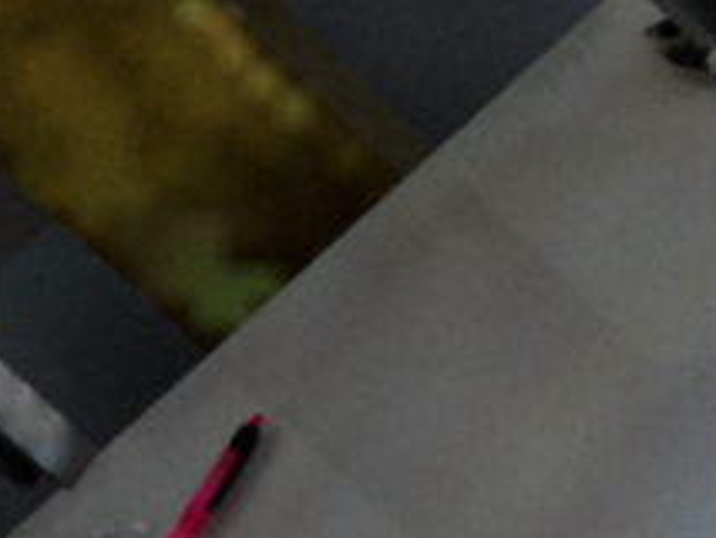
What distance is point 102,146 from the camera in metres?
1.225

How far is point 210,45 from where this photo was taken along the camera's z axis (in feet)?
3.954

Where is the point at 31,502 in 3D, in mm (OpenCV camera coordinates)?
(-231, 165, 1556)

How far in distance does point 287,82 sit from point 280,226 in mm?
86

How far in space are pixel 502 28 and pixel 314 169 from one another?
9.80 inches

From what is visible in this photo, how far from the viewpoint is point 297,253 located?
1261 mm

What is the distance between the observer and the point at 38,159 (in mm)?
1226

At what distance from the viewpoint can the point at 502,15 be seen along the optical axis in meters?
1.429

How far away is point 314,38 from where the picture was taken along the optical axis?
1.340 metres

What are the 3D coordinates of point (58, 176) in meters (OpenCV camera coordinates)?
(-0.169, -0.052, 1.231)

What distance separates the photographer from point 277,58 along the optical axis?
1224 millimetres

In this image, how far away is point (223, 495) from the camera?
97.2 centimetres

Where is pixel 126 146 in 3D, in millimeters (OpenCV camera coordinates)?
(-130, -69, 1226)

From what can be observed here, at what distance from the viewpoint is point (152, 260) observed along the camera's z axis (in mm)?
1256
